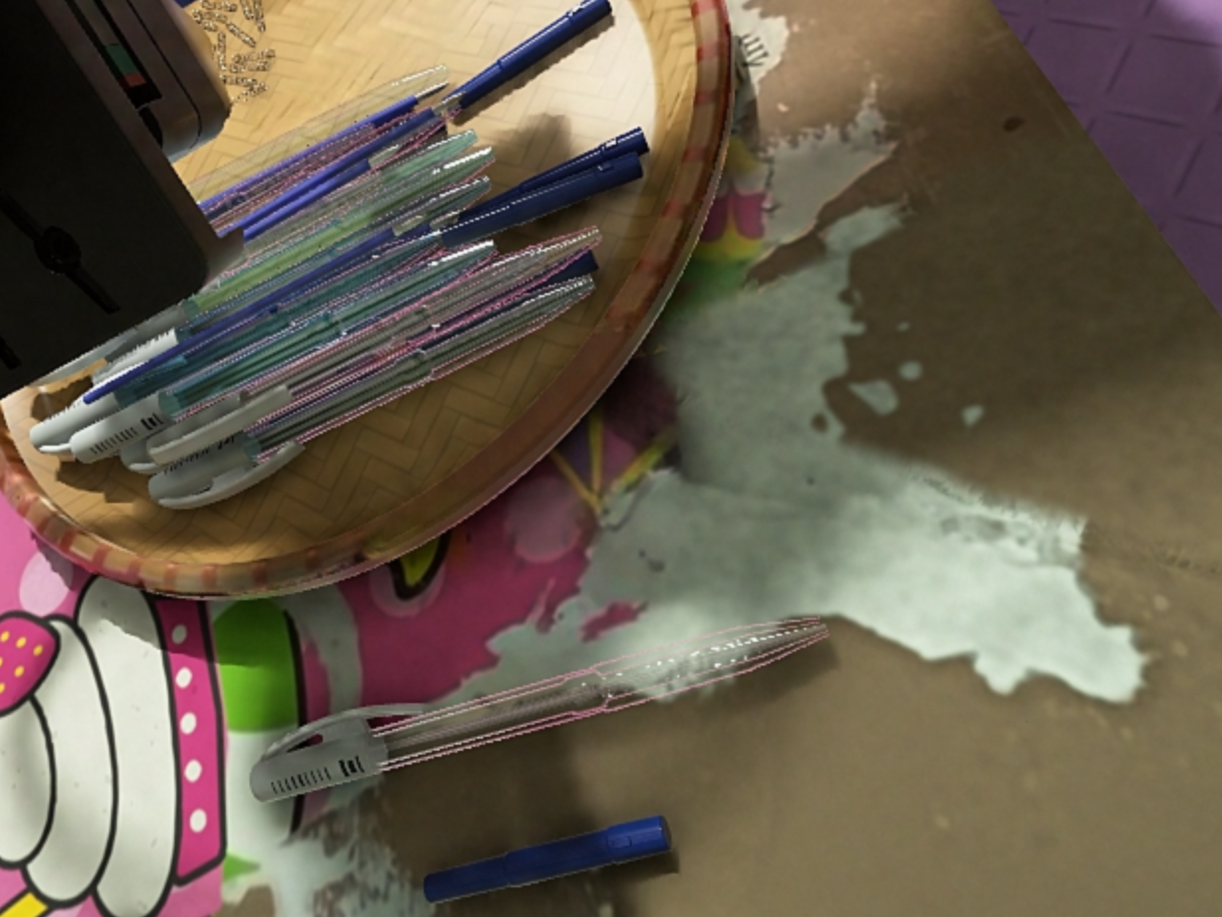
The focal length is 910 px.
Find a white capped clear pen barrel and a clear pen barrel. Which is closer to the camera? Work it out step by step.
White capped clear pen barrel: at (466, 727), depth ≈ 20.9 cm
Clear pen barrel: at (492, 333), depth ≈ 24.1 cm
Depths: 20.9 < 24.1
Answer: white capped clear pen barrel
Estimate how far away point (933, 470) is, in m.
0.20
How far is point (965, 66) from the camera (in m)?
0.23
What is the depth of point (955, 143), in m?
0.22
